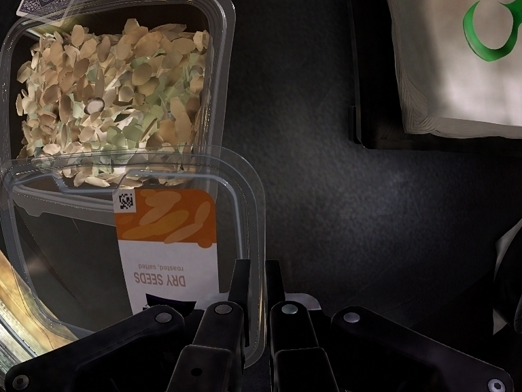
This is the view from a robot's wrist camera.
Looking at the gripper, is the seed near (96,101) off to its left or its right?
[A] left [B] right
A
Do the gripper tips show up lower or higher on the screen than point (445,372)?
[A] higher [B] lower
A
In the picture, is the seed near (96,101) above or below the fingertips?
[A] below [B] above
B
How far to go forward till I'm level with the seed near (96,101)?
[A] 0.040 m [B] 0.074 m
A
